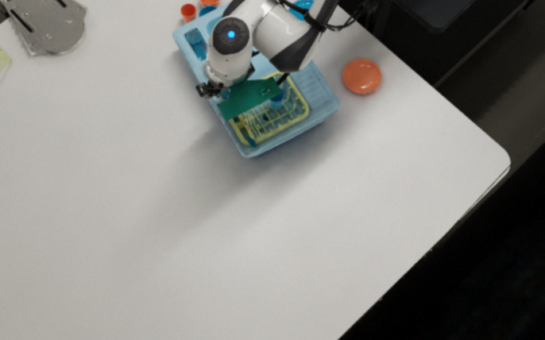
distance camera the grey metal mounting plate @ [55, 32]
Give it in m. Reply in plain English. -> The camera is 1.73 m from the grey metal mounting plate @ [55, 32].
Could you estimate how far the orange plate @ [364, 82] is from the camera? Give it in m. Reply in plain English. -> Somewhere near 1.69 m.
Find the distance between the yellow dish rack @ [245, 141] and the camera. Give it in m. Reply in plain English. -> It's 1.52 m away.
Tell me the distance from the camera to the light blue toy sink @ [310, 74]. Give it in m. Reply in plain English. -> Somewhere near 1.59 m.
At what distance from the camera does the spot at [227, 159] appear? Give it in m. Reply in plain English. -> Roughly 1.62 m.
